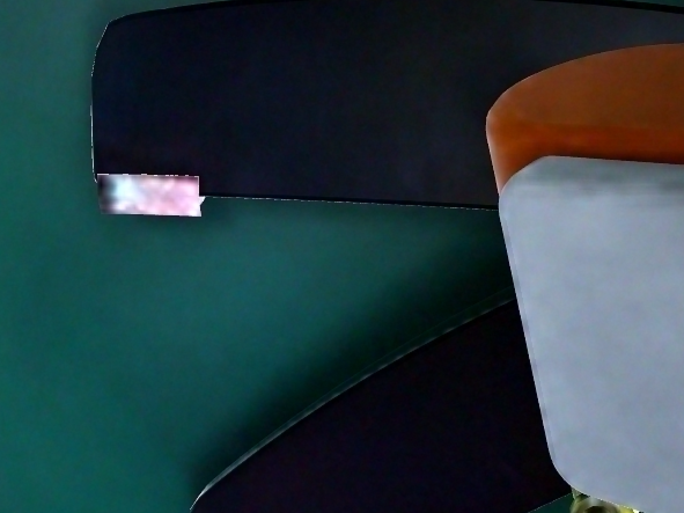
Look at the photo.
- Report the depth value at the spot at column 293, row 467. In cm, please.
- 41.4 centimetres.
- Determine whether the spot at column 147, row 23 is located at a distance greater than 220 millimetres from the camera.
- Yes.
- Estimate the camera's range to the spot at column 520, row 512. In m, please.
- 0.399 metres.
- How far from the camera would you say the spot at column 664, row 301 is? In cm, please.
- 7.1 centimetres.
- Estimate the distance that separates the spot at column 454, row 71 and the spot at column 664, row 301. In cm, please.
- 30.3 centimetres.
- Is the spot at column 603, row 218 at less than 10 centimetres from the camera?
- Yes.
